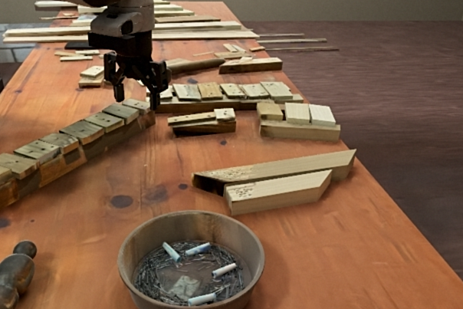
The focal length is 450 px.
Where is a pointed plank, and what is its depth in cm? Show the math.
Position in the image: (338, 163)
Opposite edges: (195, 187), (353, 164)
Size in pixels = sqrt((353 - 195)**2 + (187 - 164)**2) = 160 px
True size ~ 28.1 cm
Depth = focal length * true size / size in pixels = 450 * 28.1 / 160 = 79.0 cm
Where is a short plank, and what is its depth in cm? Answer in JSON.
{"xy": [254, 194], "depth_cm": 69.9}
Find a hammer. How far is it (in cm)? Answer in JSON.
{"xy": [19, 276], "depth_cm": 52.5}
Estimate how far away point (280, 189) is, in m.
0.712
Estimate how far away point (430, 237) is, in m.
1.896
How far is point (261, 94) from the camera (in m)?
1.070
